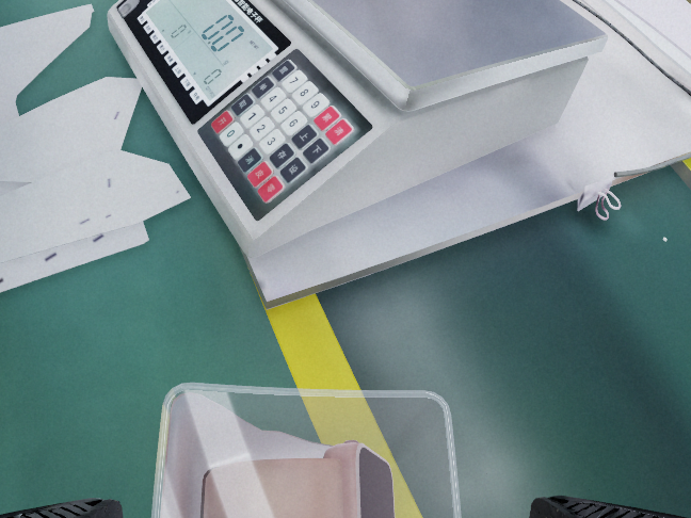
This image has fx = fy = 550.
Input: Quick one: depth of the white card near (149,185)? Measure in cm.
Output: Approx. 35.3 centimetres.
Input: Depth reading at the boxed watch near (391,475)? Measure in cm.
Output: Approx. 14.9 centimetres.
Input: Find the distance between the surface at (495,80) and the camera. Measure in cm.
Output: Approx. 32.6 centimetres.
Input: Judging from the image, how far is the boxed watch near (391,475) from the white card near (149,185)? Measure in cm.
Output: Approx. 27.4 centimetres.
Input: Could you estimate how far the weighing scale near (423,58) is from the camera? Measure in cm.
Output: Approx. 30.6 centimetres.
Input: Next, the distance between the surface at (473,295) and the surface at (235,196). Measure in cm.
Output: Approx. 17.3 centimetres.
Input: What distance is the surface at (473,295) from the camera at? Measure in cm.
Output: Approx. 36.9 centimetres.
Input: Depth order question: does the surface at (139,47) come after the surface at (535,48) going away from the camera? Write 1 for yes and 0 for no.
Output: 1
